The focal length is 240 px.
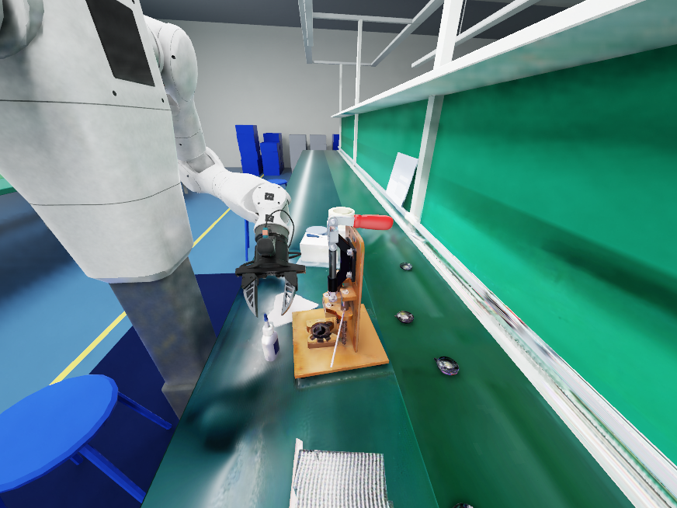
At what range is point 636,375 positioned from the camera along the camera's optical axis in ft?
1.12

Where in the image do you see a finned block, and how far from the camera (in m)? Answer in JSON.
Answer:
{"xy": [328, 506], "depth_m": 0.210}

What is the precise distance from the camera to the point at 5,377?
49.45 inches

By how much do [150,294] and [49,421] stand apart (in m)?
0.64

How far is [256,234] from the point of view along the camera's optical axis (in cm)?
55.2

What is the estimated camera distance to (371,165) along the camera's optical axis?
2.10m

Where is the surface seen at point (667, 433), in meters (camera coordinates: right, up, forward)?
(0.450, -0.246, 0.307)

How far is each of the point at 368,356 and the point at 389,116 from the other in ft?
5.07

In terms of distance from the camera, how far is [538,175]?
513 mm

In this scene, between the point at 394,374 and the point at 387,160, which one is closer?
the point at 394,374

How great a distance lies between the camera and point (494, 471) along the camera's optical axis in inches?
12.70

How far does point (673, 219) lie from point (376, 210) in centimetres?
112.8

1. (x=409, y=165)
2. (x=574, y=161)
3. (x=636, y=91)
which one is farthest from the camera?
(x=409, y=165)

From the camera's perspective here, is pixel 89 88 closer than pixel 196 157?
Yes

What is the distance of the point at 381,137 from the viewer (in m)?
1.76

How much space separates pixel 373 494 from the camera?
217mm

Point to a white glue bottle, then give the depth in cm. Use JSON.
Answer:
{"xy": [270, 346], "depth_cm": 46.9}

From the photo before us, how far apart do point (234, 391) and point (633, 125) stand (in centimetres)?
76.7

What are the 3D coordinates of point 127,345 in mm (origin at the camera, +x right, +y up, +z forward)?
(-1255, -553, 1439)

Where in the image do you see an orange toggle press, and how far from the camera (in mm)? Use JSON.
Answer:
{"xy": [311, 354], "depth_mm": 478}
